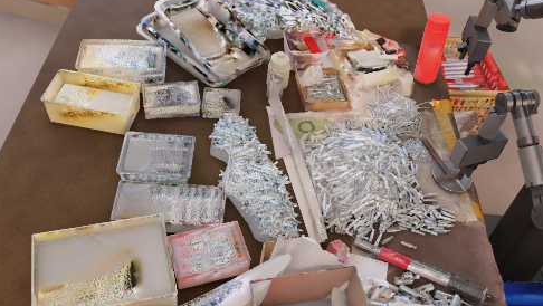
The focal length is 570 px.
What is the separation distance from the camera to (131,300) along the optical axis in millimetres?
1338

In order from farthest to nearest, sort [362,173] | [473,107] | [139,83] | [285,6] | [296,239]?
[473,107], [285,6], [139,83], [362,173], [296,239]

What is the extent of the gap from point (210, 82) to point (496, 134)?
930 millimetres

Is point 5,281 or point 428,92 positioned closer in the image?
point 5,281

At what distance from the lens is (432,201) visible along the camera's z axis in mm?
1745

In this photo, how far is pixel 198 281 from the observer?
4.794ft

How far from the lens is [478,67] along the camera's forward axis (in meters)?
2.87

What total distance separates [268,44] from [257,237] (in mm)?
913

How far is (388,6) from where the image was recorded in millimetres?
2473

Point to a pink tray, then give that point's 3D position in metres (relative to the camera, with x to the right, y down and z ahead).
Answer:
(205, 247), at (-0.175, 0.249, 1.491)

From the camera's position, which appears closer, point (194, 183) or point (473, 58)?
point (194, 183)

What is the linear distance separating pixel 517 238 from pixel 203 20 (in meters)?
1.38

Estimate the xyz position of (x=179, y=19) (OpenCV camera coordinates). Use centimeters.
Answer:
(-34.6, -50.1, 212.5)

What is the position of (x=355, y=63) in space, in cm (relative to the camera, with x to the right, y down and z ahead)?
(31.3, -33.4, 211.2)

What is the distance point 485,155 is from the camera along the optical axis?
1.67m

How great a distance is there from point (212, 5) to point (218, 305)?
1278mm

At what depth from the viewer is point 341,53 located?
84.47 inches

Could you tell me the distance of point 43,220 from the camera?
1.56 meters
